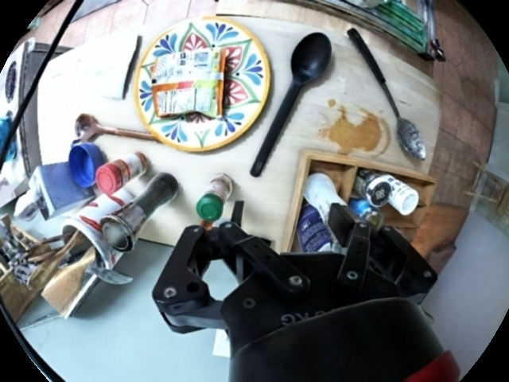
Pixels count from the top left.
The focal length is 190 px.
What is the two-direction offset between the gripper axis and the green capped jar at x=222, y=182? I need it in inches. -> 3.4 inches to the left and 1.4 inches down
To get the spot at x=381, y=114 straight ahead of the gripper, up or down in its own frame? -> Up
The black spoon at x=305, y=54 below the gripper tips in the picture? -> No
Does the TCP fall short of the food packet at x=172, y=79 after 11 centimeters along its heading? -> Yes
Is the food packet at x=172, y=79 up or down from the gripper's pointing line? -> Up
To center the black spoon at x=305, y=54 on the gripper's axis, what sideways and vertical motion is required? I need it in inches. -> 2.5 inches to the right and 8.0 inches up
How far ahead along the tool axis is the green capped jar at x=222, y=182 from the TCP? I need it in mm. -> 170 millimeters
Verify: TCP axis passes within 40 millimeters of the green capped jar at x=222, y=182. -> No
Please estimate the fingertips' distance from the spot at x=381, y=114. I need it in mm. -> 331 millimeters
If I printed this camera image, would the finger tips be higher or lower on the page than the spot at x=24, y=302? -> Higher
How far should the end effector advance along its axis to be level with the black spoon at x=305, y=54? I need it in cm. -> 19.9 centimeters
